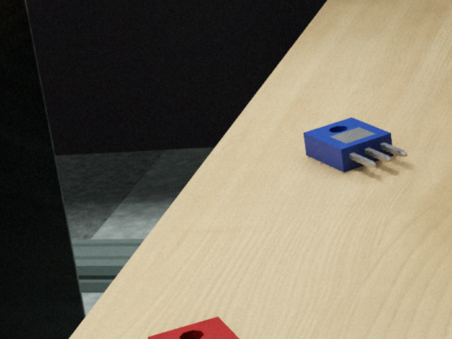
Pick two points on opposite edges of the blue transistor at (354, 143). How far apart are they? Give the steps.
True size: about 3.8 cm
Edge pixels: (312, 157), (390, 133)
Apparent size = sqrt((390 - 312)^2 + (157 - 133)^2) = 82 px
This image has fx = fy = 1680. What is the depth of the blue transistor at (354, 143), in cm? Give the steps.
Depth = focal length * true size / apparent size = 1680 * 3.8 / 82 = 77.9 cm
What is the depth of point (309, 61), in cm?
88.8
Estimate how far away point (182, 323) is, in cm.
60.6
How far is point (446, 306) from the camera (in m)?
0.59
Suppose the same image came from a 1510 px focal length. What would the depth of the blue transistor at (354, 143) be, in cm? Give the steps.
Depth = focal length * true size / apparent size = 1510 * 3.8 / 82 = 70.0 cm
